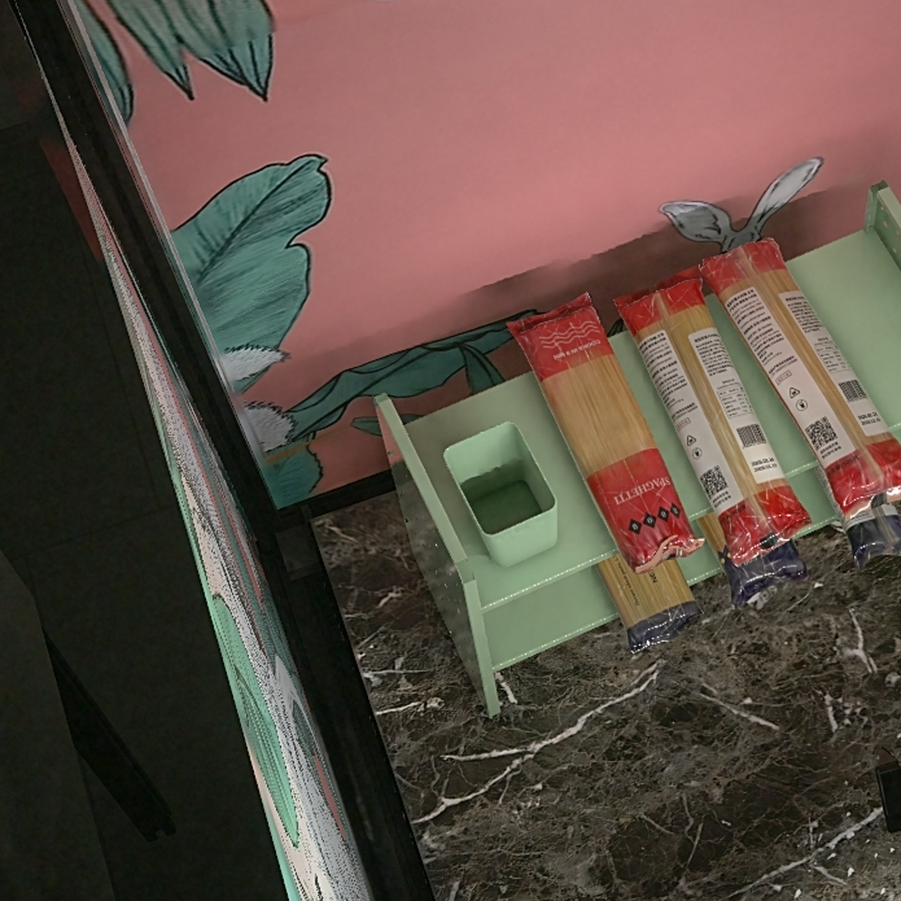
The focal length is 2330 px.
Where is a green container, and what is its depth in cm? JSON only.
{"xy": [480, 463], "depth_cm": 203.7}
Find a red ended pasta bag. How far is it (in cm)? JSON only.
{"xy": [552, 344], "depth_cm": 210.4}
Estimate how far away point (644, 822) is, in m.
2.233
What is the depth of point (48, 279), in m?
3.402
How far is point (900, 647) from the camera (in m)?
2.297
